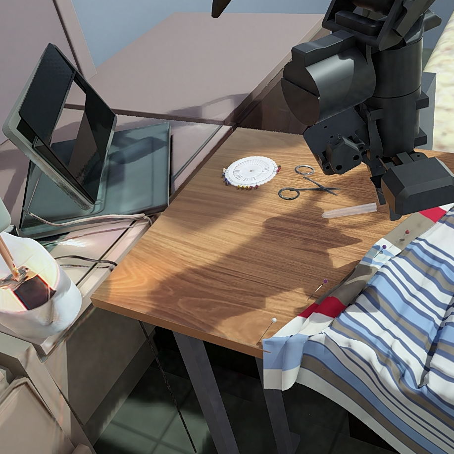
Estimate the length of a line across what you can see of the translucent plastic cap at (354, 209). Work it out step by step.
Physical size ≈ 6.8 cm
Opposite edges: (321, 215), (376, 206)
Apparent size = √((376 − 321)² + (215 − 206)²) = 56 px
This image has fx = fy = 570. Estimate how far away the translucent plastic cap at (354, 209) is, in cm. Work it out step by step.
Depth = focal length × physical size ÷ apparent size = 570 × 6.8 ÷ 56 = 69.2 cm
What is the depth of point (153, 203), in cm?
80.2
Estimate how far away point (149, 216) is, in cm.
80.3
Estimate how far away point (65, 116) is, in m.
1.106
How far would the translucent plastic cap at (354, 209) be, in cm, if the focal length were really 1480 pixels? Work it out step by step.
Depth = focal length × physical size ÷ apparent size = 1480 × 6.8 ÷ 56 = 179.7 cm
